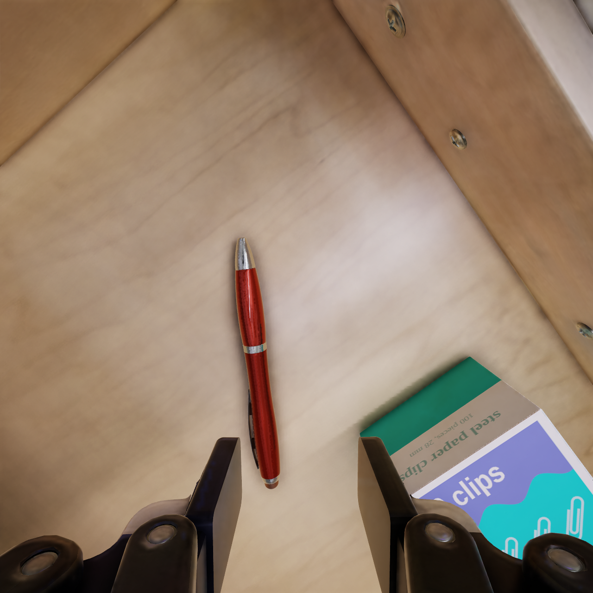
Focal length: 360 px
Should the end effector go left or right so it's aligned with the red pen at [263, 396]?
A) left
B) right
A
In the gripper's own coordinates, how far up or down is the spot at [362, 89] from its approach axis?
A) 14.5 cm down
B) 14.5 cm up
B
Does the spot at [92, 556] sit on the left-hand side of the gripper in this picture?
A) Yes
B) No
A
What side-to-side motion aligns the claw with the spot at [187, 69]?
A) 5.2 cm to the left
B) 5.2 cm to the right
A
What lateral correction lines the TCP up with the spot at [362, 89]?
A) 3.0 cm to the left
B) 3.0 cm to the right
B
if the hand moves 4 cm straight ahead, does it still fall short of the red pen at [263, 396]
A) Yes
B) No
A
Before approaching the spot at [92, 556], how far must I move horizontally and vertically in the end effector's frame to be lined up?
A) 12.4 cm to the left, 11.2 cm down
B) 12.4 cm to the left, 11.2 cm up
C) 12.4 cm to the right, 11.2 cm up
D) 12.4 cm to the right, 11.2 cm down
A
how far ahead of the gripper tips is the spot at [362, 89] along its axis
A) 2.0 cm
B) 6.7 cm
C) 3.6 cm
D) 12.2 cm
B
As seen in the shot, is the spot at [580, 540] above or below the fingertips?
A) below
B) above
A
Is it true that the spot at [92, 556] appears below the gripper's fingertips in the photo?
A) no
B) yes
B
